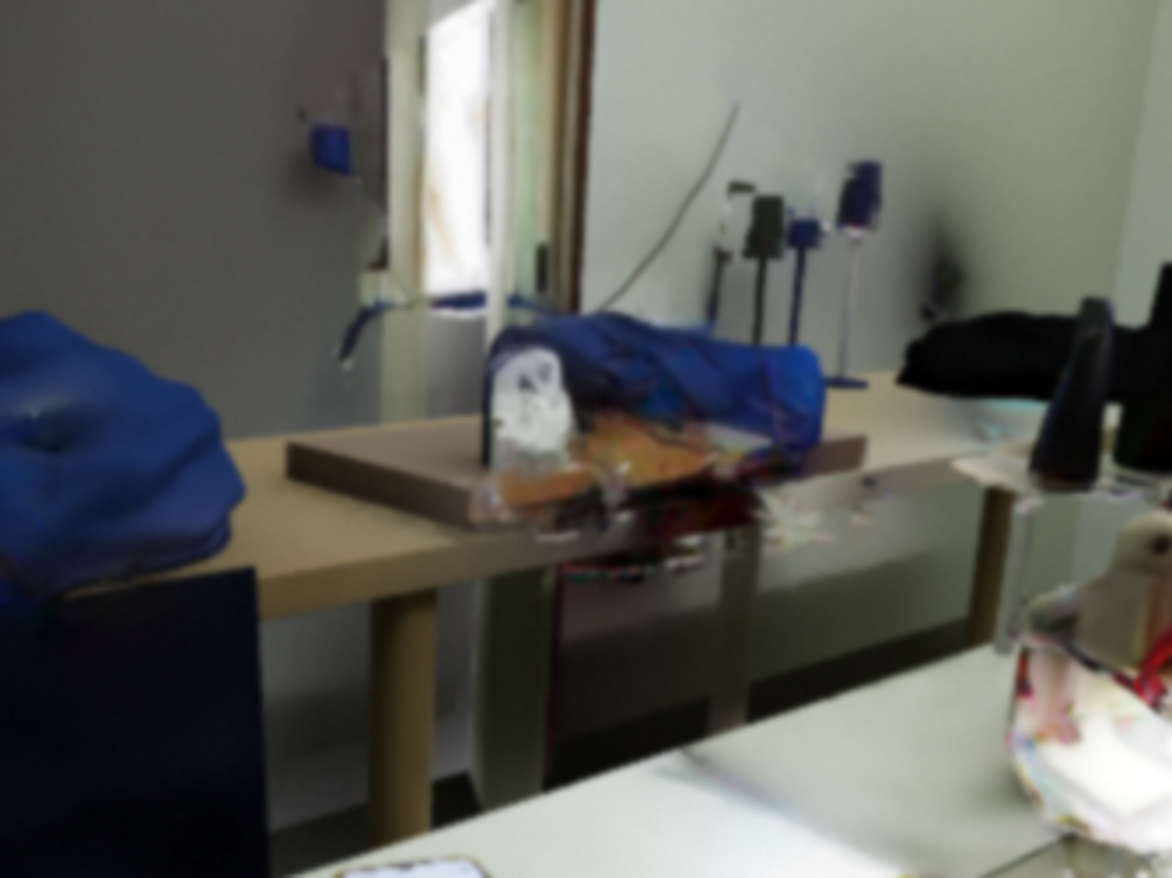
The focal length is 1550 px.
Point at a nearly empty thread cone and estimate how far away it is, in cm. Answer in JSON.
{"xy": [1065, 463], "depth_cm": 106.0}
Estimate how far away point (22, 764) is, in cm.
130.5
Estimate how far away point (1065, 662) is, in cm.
69.4
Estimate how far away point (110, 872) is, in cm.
138.2
